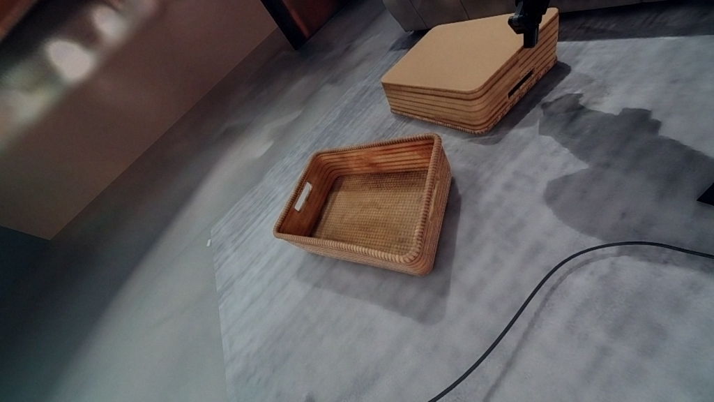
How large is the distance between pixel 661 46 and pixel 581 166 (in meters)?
0.336

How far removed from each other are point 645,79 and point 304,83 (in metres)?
1.694

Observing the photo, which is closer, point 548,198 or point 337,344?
point 548,198

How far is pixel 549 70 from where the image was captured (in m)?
0.577

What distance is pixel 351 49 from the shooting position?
154.6cm

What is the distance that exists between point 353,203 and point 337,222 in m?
0.073

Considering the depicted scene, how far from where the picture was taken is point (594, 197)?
0.381m

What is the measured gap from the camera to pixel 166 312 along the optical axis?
35.33 inches

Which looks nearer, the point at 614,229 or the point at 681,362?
the point at 681,362

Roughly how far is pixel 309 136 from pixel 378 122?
402 mm

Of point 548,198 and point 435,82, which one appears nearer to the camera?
point 548,198

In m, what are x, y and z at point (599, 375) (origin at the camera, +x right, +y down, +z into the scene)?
(0.303, 0.217, 0.279)

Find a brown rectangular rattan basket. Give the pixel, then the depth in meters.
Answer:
(371, 181), 0.677 meters

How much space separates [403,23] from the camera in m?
1.066

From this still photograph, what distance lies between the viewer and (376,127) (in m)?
0.839

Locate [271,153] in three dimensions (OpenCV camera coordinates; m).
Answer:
(-0.476, -0.262, 1.247)

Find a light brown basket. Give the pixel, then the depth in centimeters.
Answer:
(487,67), 51.6 centimeters

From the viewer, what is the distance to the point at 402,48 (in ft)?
3.632

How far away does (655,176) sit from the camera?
356 millimetres
